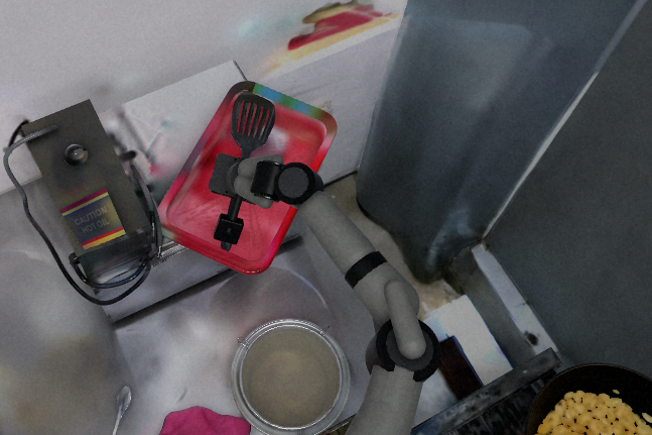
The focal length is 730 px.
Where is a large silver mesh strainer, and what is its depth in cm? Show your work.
Position in the image: (282, 386)
Edge pixels: (288, 324), (293, 429)
Size in pixels = √((293 - 288)² + (429 - 324)²) = 105 px
Actual size ≈ 19.6 cm
Depth = focal length · actual size / size in pixels = 730 · 19.6 / 105 = 136.3 cm
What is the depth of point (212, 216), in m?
1.372
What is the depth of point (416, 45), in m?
1.889
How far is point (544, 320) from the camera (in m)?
2.188
